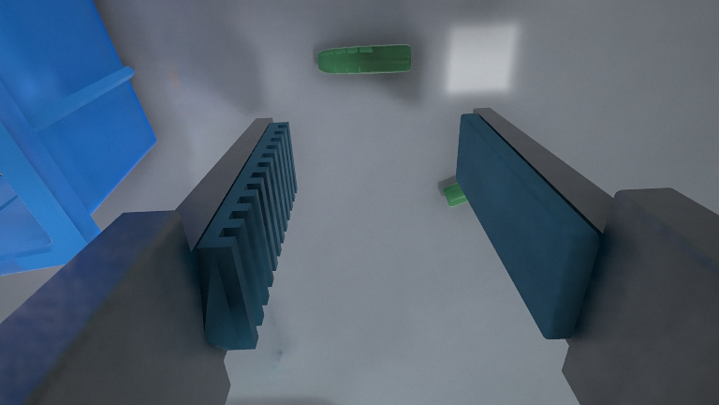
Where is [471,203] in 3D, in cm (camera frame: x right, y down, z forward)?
(2.3, 0.0, 7.9)

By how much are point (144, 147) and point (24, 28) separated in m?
0.039

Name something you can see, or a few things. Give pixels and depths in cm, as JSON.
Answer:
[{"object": "green cylinder", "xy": [357, 57], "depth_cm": 10.0}]

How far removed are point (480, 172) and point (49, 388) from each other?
0.217ft

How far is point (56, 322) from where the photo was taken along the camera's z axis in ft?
0.085

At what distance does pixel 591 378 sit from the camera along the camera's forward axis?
4.5 centimetres

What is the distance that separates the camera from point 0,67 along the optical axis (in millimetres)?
70

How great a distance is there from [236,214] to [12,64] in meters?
0.060

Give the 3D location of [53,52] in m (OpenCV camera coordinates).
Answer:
(-0.064, -0.031, 0.083)

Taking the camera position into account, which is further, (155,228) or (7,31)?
(7,31)

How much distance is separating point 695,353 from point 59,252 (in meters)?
0.099

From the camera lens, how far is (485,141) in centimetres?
6.9

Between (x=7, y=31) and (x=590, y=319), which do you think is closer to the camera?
(x=590, y=319)

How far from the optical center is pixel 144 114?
0.113 m

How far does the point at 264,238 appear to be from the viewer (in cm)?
5.8

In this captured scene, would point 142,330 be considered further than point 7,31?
No

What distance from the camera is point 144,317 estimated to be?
3.2 centimetres

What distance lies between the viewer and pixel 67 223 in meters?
0.075
